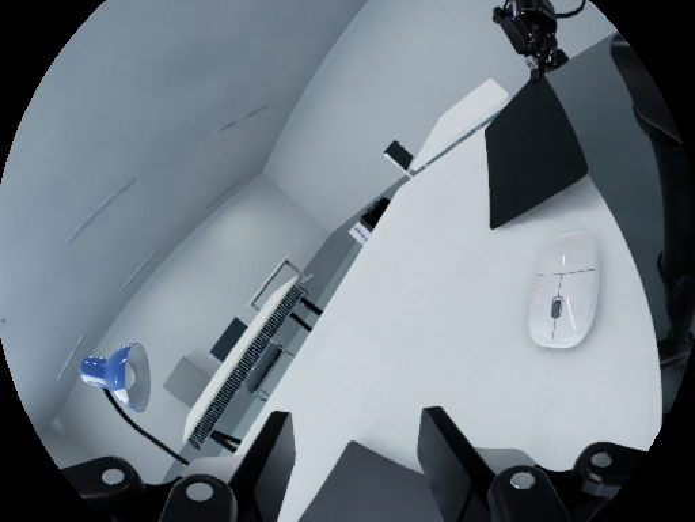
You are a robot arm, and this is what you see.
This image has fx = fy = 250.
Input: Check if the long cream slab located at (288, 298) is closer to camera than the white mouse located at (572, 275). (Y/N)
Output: N.
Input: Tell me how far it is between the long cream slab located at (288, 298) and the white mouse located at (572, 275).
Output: Approx. 139.3 centimetres.
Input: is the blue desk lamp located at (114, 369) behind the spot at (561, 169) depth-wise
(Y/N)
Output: Y.
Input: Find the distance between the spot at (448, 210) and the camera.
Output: Approx. 44.5 centimetres.
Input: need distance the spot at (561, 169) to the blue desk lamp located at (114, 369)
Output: Approx. 61.4 centimetres.
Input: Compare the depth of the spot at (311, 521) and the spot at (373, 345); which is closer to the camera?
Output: The spot at (311, 521).
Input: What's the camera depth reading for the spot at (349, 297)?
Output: Approx. 54.3 centimetres.
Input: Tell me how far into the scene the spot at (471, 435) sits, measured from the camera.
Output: Approx. 13.3 centimetres.
